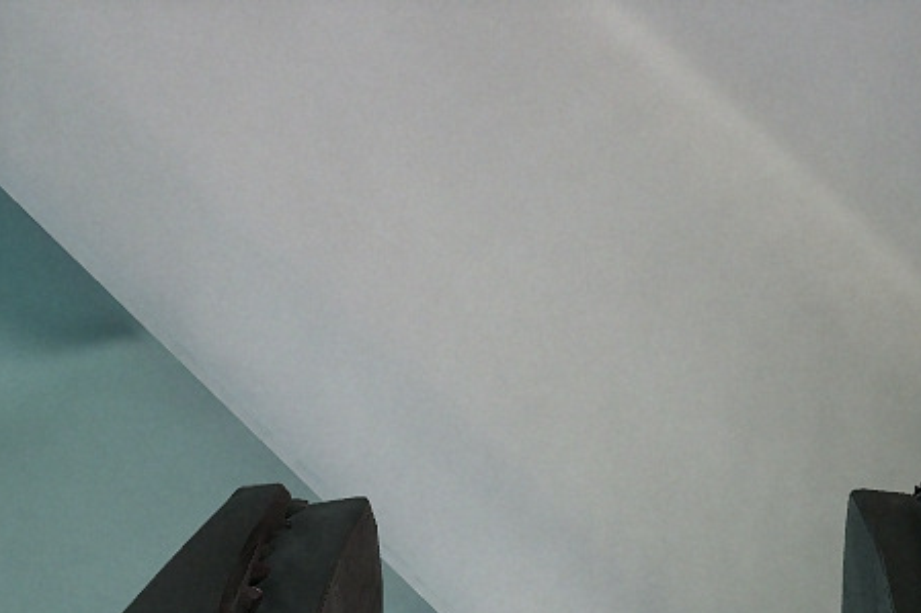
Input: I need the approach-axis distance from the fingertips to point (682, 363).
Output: About 6.9 in.
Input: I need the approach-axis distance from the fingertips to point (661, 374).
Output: About 6.9 in.
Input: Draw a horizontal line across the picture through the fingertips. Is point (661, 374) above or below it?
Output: Above.
